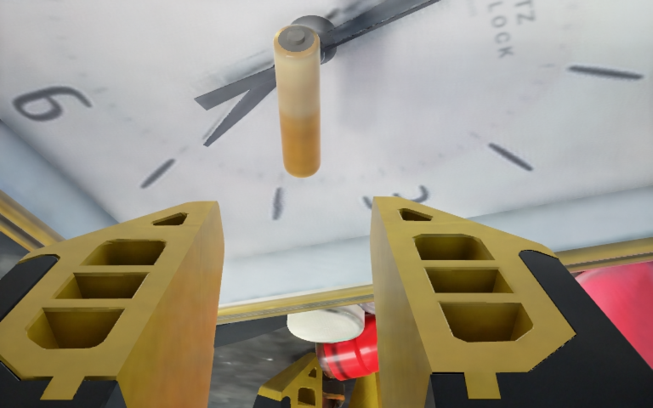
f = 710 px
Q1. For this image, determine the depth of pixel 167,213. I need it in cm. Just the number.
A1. 12.8

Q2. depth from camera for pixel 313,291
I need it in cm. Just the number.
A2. 27.4

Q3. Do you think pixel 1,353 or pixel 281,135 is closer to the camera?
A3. pixel 1,353

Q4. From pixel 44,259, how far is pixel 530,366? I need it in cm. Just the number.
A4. 7.3

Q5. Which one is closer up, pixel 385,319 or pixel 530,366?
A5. pixel 530,366

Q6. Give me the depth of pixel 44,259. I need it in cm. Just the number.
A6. 10.9

